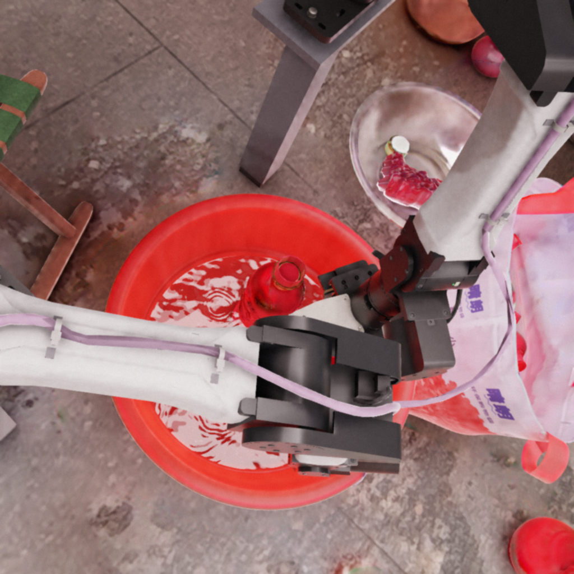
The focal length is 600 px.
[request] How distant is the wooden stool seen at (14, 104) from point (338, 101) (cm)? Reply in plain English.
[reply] Close to 71.2 cm.
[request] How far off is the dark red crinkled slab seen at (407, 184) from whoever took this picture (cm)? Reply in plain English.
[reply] Approximately 111.3 cm.
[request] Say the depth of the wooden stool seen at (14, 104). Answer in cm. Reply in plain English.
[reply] Close to 69.6 cm.
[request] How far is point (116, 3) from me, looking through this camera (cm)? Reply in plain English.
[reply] 117.5 cm, roughly.
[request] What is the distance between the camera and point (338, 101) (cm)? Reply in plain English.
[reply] Approximately 124.3 cm.
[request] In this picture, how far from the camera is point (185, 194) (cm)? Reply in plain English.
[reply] The camera is 107.0 cm from point (185, 194).
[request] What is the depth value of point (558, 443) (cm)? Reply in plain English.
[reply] The depth is 76.0 cm.
